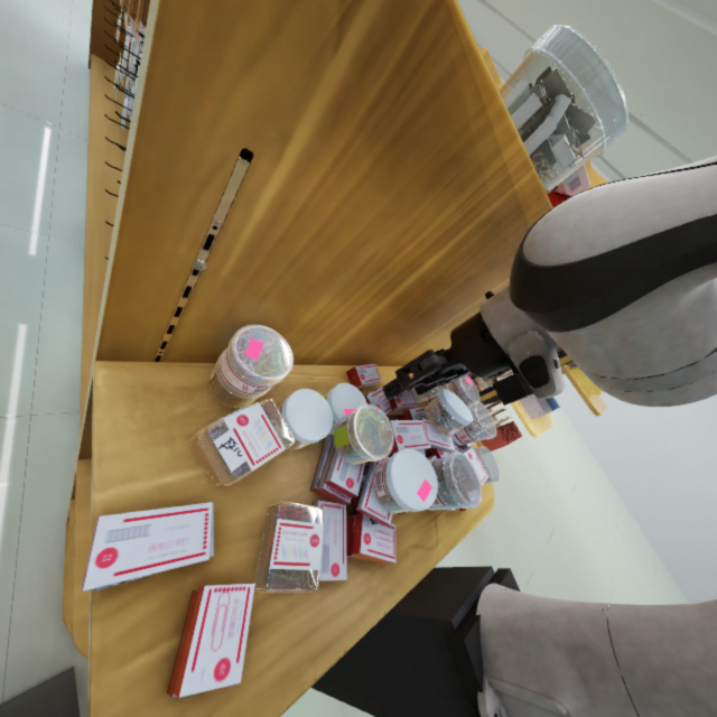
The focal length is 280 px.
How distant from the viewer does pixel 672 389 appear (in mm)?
195

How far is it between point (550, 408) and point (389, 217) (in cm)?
189.3

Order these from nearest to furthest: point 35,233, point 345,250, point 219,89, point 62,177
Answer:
1. point 219,89
2. point 345,250
3. point 35,233
4. point 62,177

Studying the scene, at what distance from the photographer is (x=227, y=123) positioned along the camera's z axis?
5.32 inches

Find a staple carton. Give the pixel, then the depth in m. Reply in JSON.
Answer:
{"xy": [112, 561], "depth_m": 0.174}

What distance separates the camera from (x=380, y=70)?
137 millimetres

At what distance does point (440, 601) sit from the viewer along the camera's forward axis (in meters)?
0.41

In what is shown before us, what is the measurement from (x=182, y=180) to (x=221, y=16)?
2.74 inches

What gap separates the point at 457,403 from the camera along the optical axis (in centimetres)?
42.0

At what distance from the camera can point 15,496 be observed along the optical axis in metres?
0.77

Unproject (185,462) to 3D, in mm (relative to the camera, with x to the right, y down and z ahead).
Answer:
(-155, 93, 252)

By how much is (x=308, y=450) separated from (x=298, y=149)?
0.955 ft

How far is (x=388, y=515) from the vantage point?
0.30 meters

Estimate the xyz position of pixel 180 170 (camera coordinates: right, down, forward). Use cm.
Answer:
(-9.2, -9.7, 14.5)

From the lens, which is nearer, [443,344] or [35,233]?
[443,344]

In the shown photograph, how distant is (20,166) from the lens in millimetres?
1234

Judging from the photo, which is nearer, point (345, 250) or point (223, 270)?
point (223, 270)

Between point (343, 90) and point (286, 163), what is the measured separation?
45 mm
